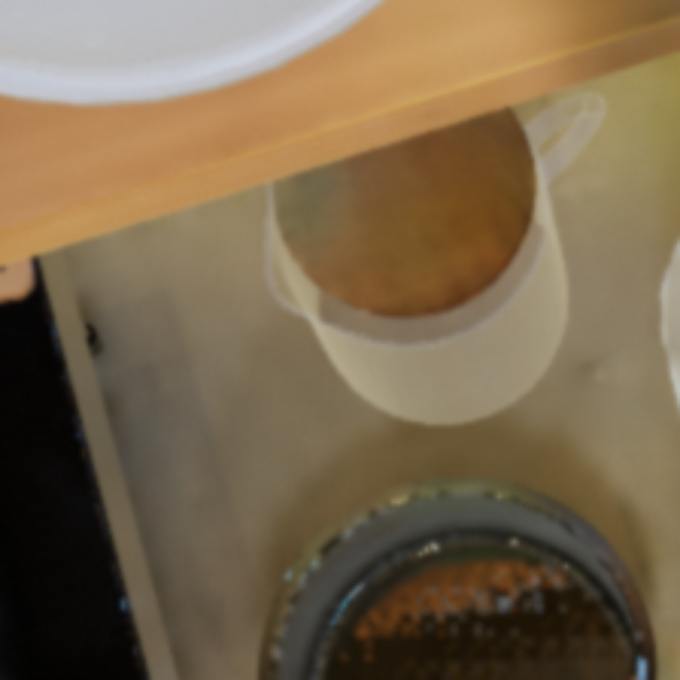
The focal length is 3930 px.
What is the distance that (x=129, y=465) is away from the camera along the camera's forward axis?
1.843 meters

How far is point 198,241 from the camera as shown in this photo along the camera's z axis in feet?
6.110

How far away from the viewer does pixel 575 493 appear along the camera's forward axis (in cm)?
181.7

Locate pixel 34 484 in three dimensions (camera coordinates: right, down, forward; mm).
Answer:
(-137, 65, 1780)

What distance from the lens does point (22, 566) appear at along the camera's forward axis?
69.80 inches

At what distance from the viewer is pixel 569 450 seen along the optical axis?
1.821 meters

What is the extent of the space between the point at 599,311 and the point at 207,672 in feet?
0.810

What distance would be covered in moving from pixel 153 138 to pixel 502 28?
0.403 feet

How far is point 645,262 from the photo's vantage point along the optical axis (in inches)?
72.30

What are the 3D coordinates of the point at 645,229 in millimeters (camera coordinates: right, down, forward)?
(143, -52, 1840)

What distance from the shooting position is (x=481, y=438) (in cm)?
182.7

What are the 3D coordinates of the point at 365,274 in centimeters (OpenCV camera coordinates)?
(1.1, -2.7, 164.2)

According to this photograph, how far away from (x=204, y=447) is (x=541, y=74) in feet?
1.801

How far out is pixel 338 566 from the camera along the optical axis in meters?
1.759

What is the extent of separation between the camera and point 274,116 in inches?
51.89
